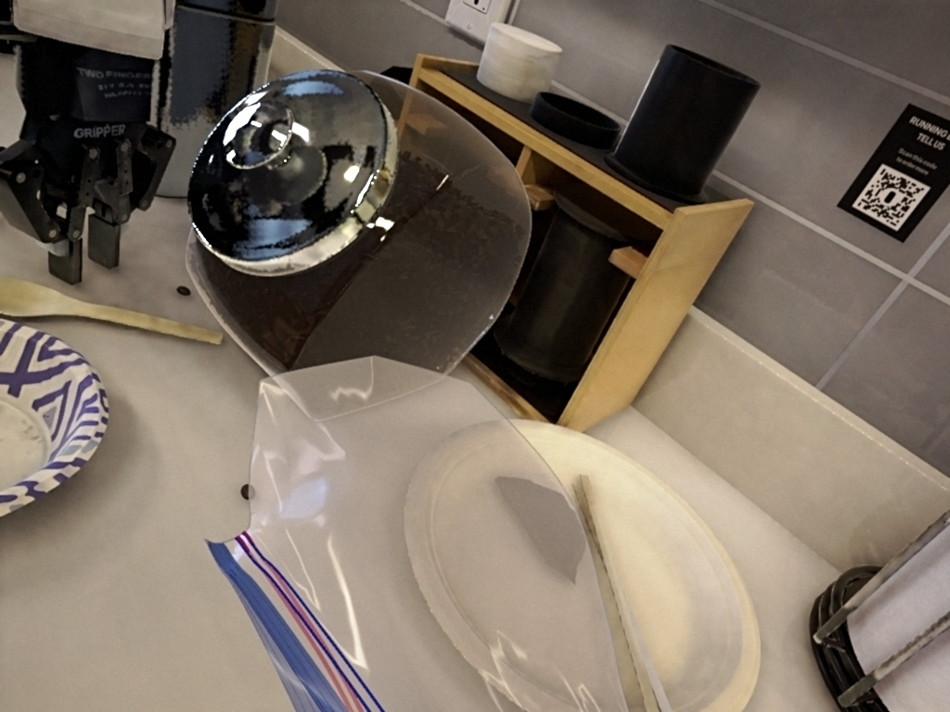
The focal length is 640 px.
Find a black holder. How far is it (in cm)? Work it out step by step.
Location: (659, 129)
Edges: (637, 104), (727, 146)
Size in the image = √((727 − 637)² + (146 − 104)²) = 99 px
Actual size ≈ 6.6 cm
Distance from the camera = focal length × actual size / size in the image = 640 × 6.6 / 99 = 42.7 cm
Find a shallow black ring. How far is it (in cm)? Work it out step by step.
Location: (567, 120)
Edges: (532, 102), (616, 138)
Size in the image = √((616 − 532)² + (138 − 102)²) = 91 px
Actual size ≈ 6.9 cm
Distance from the camera = focal length × actual size / size in the image = 640 × 6.9 / 91 = 48.5 cm
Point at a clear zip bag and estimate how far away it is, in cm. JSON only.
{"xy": [455, 596], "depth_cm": 29.4}
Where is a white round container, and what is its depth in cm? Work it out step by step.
Location: (507, 56)
Edges: (483, 51), (552, 77)
Size in the image = √((552 − 483)² + (77 − 51)²) = 74 px
Actual size ≈ 5.9 cm
Distance from the camera = focal length × actual size / size in the image = 640 × 5.9 / 74 = 51.0 cm
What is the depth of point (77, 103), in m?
0.37
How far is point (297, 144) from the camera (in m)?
0.35
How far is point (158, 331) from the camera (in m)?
0.44
